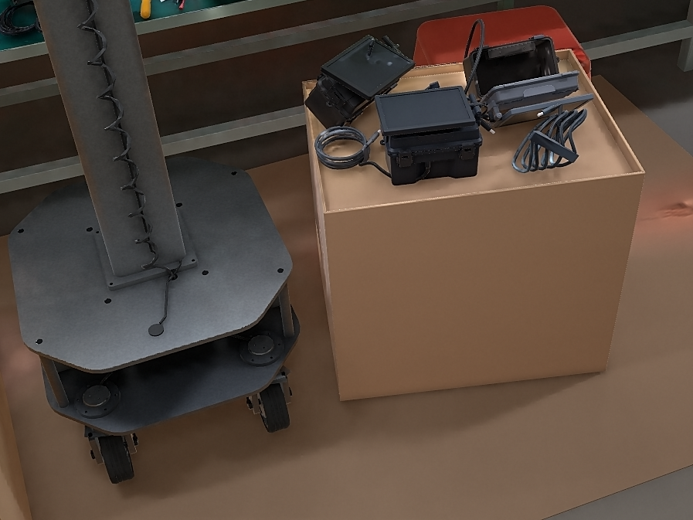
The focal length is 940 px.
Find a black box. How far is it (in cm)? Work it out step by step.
Location: (350, 90)
Edge pixels: (312, 113), (398, 45)
Size in pixels = sqrt((398 - 312)^2 + (113 - 45)^2) = 110 px
True size ≈ 21.6 cm
Depth = focal length * true size / size in pixels = 940 * 21.6 / 110 = 184.6 cm
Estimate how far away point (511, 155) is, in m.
1.792
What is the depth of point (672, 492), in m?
1.812
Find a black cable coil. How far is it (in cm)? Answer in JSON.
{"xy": [15, 29], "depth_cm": 185.9}
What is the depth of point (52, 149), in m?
2.849
